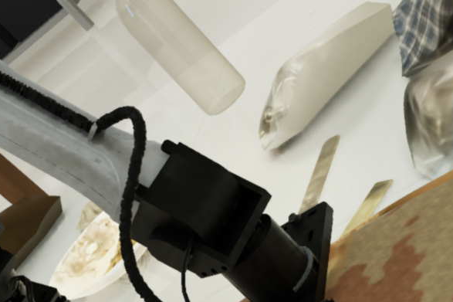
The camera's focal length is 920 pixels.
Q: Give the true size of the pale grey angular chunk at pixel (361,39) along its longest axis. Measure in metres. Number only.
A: 0.24
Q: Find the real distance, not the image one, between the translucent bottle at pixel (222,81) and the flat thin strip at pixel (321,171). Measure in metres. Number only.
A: 0.45
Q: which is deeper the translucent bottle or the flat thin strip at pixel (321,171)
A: translucent bottle
